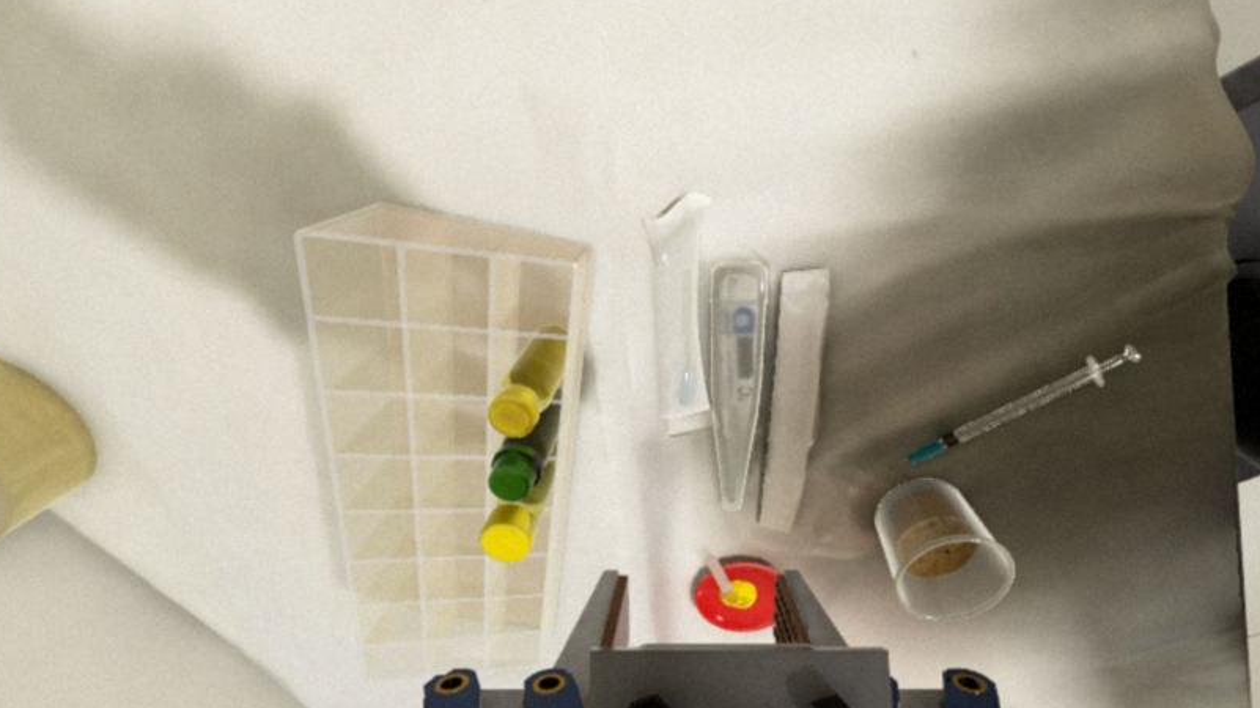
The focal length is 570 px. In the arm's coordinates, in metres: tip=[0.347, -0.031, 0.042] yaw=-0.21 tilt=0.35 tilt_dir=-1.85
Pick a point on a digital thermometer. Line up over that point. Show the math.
Digital thermometer: pixel (738, 365)
Spot straight below the gripper: (701, 397)
Gap right in the picture ≈ 0.017 m
Gap up in the picture ≈ 0.021 m
Picture right, in the arm's axes = (cos(yaw), sin(yaw)) = (cos(-0.21), sin(-0.21)) = (0.978, -0.208)
Picture up, in the arm's axes = (-sin(yaw), cos(yaw)) = (0.208, 0.978)
Move = gap right × picture right + gap up × picture up = 0.017 × (0.978, -0.208) + 0.021 × (0.208, 0.978) = (0.021, 0.017) m
New position = tip + move = (0.347, -0.031) + (0.021, 0.017) = (0.368, -0.014) m
Length of the move = √(0.021² + 0.017²) = 0.027 m
Lined up already (within 0.02 m)? 0.027 ≥ 0.02, so no
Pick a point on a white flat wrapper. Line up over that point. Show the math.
White flat wrapper: pixel (798, 318)
Spot straight below the gripper: (701, 397)
Gap right in the picture ≈ 0.044 m
Gap up in the picture ≈ 0.041 m
Picture right, in the arm's axes = (cos(yaw), sin(yaw)) = (cos(-0.21), sin(-0.21)) = (0.978, -0.208)
Picture up, in the arm's axes = (-sin(yaw), cos(yaw)) = (0.208, 0.978)
Move = gap right × picture right + gap up × picture up = 0.044 × (0.978, -0.208) + 0.041 × (0.208, 0.978) = (0.052, 0.031) m
New position = tip + move = (0.347, -0.031) + (0.052, 0.031) = (0.399, 0.000) m
Length of the move = √(0.052² + 0.031²) = 0.061 m
Lined up already (within 0.02 m)? 0.061 ≥ 0.02, so no
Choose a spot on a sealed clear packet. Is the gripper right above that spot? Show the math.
Sealed clear packet: pixel (674, 383)
Spot straight below the gripper: (701, 397)
Gap right in the picture ≈ -0.013 m
Gap up in the picture ≈ 0.010 m
Picture right, in the arm's axes = (cos(yaw), sin(yaw)) = (cos(-0.21), sin(-0.21)) = (0.978, -0.208)
Picture up, in the arm's axes = (-sin(yaw), cos(yaw)) = (0.208, 0.978)
Move = gap right × picture right + gap up × picture up = -0.013 × (0.978, -0.208) + 0.010 × (0.208, 0.978) = (-0.011, 0.012) m
New position = tip + move = (0.347, -0.031) + (-0.011, 0.012) = (0.336, -0.019) m
Length of the move = √((-0.011)² + 0.012²) = 0.016 m
Lined up (within 0.02 m)? 0.016 < 0.02, so yes
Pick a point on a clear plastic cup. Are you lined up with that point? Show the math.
Clear plastic cup: pixel (911, 507)
Spot straight below the gripper: (701, 397)
Gap right in the picture ≈ 0.111 m
Gap up in the picture ≈ -0.054 m
Picture right, in the arm's axes = (cos(yaw), sin(yaw)) = (cos(-0.21), sin(-0.21)) = (0.978, -0.208)
Picture up, in the arm's axes = (-sin(yaw), cos(yaw)) = (0.208, 0.978)
Move = gap right × picture right + gap up × picture up = 0.111 × (0.978, -0.208) + (-0.054) × (0.208, 0.978) = (0.097, -0.076) m
New position = tip + move = (0.347, -0.031) + (0.097, -0.076) = (0.444, -0.107) m
Length of the move = √(0.097² + (-0.076)²) = 0.123 m
Lined up (within 0.02 m)? 0.123 ≥ 0.02, so no
